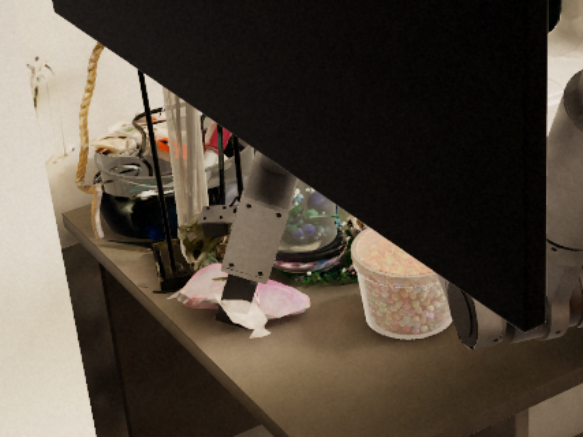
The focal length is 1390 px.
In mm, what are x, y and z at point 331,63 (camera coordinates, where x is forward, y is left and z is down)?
(899, -26, -100)

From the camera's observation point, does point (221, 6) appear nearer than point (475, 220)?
No

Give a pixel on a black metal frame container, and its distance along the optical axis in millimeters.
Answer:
(189, 150), 1366 millimeters

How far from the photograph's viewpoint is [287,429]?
1189mm

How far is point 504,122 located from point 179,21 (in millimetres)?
411

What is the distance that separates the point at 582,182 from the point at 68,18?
0.615 m

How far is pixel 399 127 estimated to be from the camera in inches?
33.41

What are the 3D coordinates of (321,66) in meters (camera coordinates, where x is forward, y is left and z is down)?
(0.911, -0.020, -0.100)

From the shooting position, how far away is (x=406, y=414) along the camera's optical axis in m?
1.193

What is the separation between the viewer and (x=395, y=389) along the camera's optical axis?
1.226 m

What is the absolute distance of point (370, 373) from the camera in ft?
4.102

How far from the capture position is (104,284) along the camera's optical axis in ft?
5.174

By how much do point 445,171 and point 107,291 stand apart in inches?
32.40

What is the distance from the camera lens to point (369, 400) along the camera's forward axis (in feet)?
3.985

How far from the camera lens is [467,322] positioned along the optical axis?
1020mm

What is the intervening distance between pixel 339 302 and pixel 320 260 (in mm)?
50

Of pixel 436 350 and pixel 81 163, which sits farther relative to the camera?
pixel 81 163

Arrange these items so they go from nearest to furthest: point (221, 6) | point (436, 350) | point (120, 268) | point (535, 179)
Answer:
point (535, 179)
point (221, 6)
point (436, 350)
point (120, 268)
